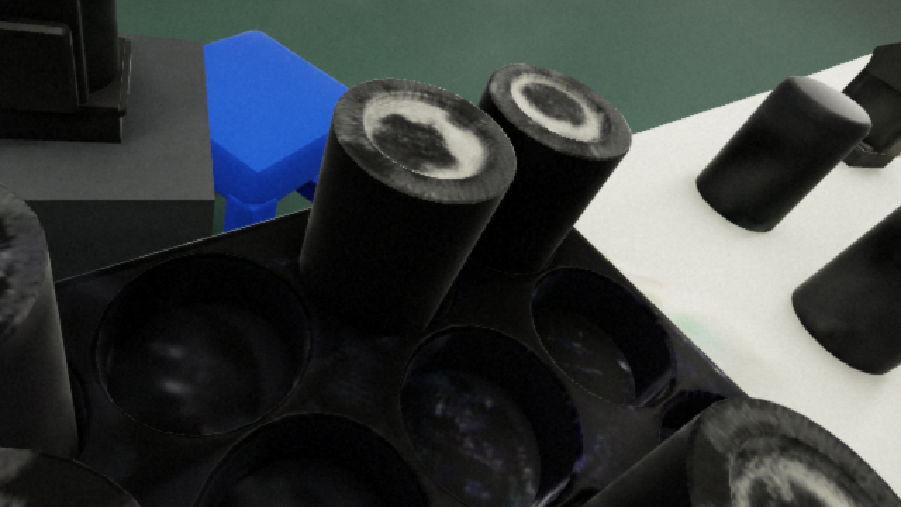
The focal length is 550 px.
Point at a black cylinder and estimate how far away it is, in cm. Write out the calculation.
Location: (784, 158)
Opposite edges: (747, 119), (814, 186)
Size in the image = √((814 - 747)² + (186 - 119)²) = 95 px
Actual size ≈ 5.9 cm
Depth = focal length · actual size / size in the image = 550 · 5.9 / 95 = 34.2 cm
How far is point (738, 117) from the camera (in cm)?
53.0
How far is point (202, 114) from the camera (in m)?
0.30
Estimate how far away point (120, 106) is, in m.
0.26
